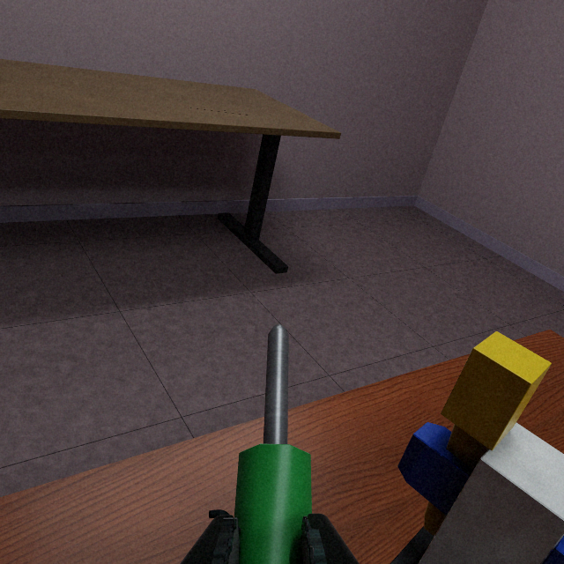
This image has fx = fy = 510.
Input: How much up-down offset separates the yellow block from the TCP's approach line in the tool frame, in mm?
Output: Just 7 millimetres up.
Input: Give the depth of the yellow block relative to the camera. Report lengths in mm.
Output: 131 millimetres from the camera.
Input: To center the gripper on the yellow block, go left or right?
Output: Right for the yellow block.
